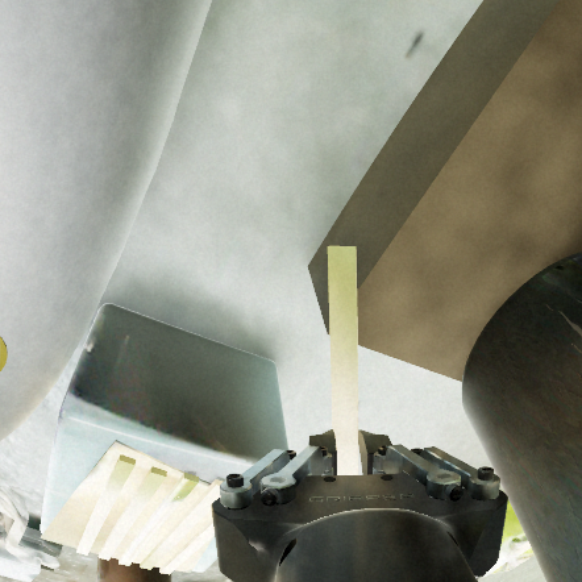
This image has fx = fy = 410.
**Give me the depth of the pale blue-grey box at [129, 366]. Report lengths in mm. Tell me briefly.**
In camera coordinates, the pale blue-grey box at [129, 366] has a depth of 342 mm.

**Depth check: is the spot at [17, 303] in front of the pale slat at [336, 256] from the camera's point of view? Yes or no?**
yes

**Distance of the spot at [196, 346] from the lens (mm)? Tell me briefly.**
The range from the camera to the spot at [196, 346] is 414 mm.

